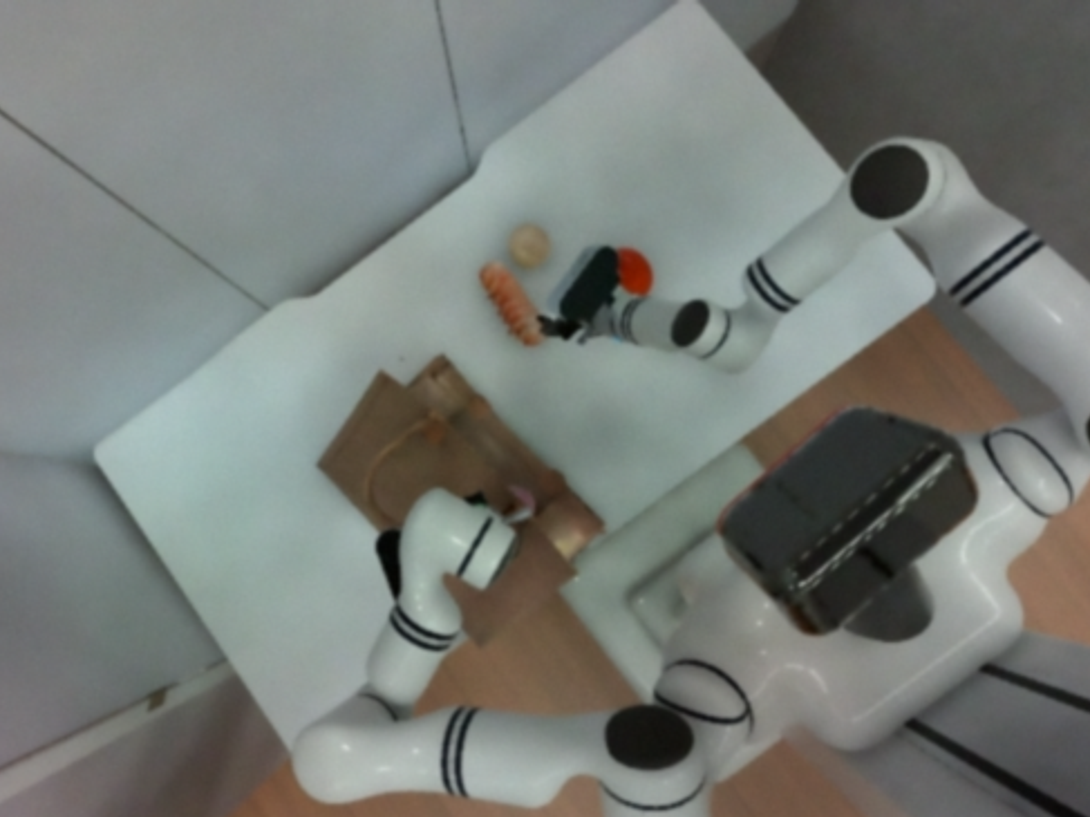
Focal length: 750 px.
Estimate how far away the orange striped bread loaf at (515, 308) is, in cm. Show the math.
Actual size ≈ 14.6 cm
Opposite edges: (489, 262), (537, 346)
Size in the image = √((537 - 489)² + (346 - 262)²) = 97 px
Depth = focal length × actual size / size in the image = 750 × 14.6 / 97 = 112.9 cm
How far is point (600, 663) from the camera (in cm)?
183.4
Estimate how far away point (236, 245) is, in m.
0.983
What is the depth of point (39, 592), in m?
0.906
